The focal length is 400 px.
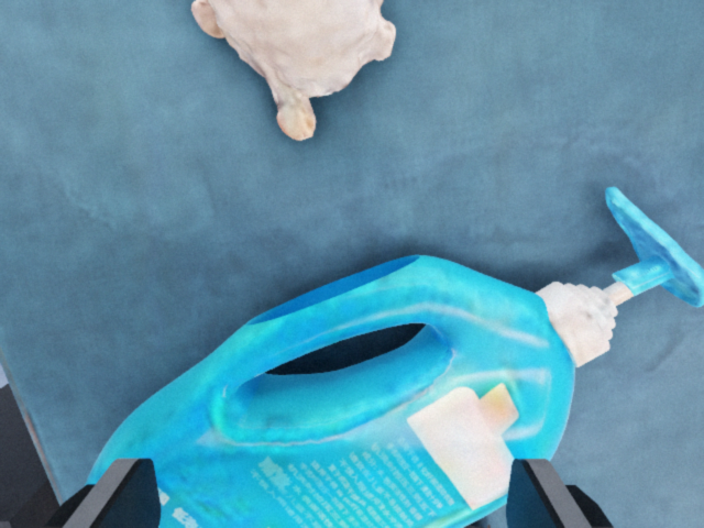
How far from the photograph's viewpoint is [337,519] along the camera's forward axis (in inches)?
6.71

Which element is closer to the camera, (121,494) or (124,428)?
(121,494)

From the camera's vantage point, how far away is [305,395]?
177 mm

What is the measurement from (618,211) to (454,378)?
4.05 inches

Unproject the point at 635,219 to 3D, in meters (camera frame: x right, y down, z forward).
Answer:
(0.117, -0.018, 0.164)

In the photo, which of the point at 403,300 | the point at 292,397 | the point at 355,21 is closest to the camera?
the point at 355,21

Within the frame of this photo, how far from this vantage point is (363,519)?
0.559 feet

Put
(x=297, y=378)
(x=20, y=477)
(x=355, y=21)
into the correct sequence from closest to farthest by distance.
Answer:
(x=355, y=21) < (x=297, y=378) < (x=20, y=477)

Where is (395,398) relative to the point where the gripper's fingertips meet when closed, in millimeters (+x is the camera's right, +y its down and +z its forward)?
(22, 2, 60)

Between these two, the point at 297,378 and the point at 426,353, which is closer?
the point at 426,353

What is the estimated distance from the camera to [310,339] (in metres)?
0.156

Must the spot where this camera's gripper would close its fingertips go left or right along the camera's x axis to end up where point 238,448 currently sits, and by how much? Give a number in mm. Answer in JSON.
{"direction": "left", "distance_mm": 42}

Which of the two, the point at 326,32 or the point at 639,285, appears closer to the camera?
the point at 326,32

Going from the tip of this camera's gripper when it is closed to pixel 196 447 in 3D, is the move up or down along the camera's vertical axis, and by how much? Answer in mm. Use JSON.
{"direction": "down", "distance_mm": 22}

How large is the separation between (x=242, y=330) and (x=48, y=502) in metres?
0.242

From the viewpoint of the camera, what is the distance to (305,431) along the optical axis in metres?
0.162

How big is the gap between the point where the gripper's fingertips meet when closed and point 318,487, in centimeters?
7.6

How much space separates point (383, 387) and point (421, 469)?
36 millimetres

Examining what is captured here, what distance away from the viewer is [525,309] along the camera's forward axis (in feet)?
0.532

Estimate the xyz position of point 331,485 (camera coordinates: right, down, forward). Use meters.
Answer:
(-0.008, 0.092, 0.165)

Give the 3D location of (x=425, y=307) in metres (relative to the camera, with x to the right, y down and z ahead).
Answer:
(0.029, 0.017, 0.156)

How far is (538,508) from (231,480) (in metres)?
0.127

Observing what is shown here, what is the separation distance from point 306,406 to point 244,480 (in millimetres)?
38

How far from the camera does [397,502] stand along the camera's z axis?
16.8 cm

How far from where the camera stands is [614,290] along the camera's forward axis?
169 millimetres

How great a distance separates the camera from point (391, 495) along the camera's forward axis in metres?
0.167
